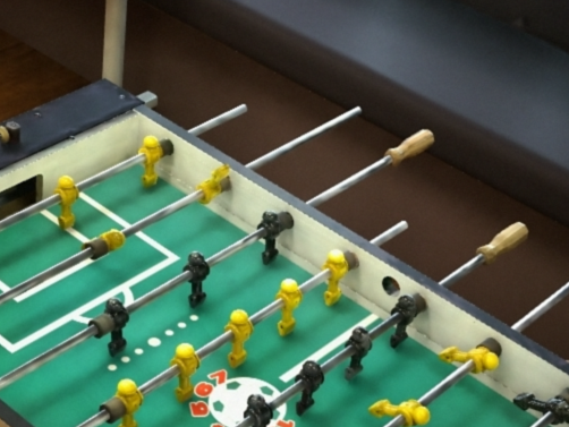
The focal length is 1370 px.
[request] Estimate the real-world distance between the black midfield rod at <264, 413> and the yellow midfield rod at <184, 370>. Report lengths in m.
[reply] 0.15
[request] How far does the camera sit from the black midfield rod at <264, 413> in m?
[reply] 2.01
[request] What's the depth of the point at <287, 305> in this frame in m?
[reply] 2.24
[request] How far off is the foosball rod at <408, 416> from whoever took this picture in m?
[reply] 2.04
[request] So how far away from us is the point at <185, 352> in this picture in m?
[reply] 2.07
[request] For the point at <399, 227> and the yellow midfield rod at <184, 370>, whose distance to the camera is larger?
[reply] point at <399, 227>
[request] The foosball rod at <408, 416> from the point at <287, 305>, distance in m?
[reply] 0.30
